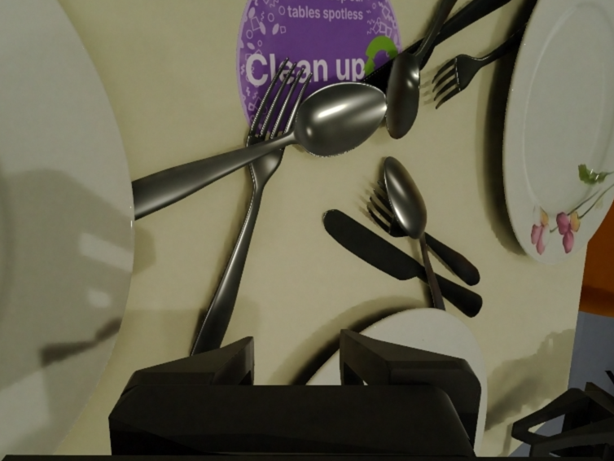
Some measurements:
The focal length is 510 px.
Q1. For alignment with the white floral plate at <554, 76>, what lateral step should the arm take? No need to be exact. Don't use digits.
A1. twenty-two centimetres right

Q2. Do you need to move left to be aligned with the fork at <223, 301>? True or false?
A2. true

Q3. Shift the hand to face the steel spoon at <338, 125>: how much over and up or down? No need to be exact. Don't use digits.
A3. two centimetres right and seven centimetres up

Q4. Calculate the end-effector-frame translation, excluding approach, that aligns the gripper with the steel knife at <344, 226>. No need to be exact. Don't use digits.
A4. three centimetres right and one centimetre up

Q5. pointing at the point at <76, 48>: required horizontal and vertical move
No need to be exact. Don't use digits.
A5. eight centimetres left and ten centimetres up

